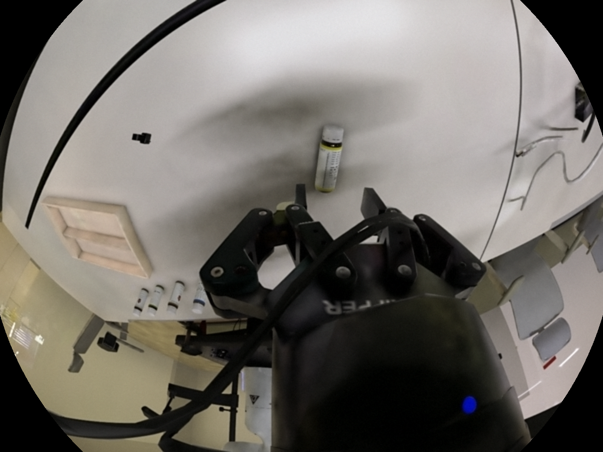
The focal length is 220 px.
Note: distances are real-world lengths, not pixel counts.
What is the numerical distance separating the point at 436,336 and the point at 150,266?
0.497 metres

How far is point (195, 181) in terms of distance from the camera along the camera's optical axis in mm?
261

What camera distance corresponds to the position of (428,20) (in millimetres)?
126

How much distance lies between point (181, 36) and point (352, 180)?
269 mm

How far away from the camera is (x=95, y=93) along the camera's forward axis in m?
0.154

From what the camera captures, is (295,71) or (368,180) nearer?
(295,71)

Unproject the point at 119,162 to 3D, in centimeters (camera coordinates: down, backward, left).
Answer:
(-9.2, -22.7, 26.3)

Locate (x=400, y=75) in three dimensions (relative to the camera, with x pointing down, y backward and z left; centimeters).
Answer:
(-16.2, -17.7, -10.6)

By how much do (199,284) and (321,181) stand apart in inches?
12.40

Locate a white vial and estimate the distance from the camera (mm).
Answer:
[329, 161], 226 mm

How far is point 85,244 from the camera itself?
0.339m

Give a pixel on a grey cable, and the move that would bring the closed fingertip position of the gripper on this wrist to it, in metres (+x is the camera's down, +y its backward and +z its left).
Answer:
(536,172), offset (-0.062, -0.022, -0.358)

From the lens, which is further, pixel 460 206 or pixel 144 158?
pixel 460 206

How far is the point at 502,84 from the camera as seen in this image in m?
0.156

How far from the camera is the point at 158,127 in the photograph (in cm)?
20.5

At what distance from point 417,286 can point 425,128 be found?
0.740 feet

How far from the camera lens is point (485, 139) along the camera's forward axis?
0.216m

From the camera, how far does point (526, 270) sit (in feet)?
2.965

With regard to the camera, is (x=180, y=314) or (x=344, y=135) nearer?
(x=344, y=135)

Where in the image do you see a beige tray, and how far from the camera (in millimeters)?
(78, 228), 305 millimeters
